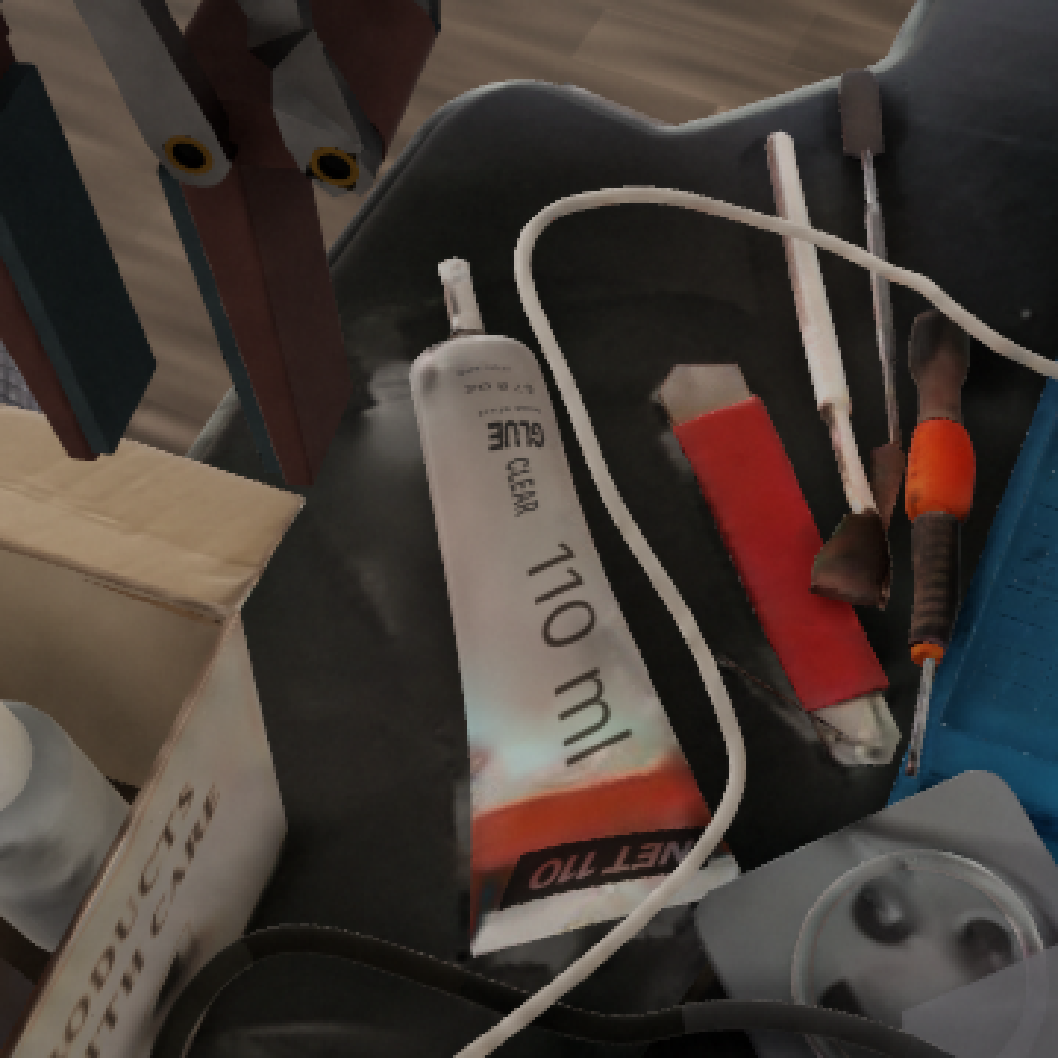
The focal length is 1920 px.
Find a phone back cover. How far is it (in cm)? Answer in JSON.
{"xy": [815, 918], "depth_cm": 41.6}
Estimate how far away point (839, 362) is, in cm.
49.8
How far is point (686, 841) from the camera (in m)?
0.435
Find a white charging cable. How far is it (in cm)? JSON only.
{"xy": [530, 1015], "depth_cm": 39.7}
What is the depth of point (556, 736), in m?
0.447
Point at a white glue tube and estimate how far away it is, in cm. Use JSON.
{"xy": [536, 733], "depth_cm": 44.8}
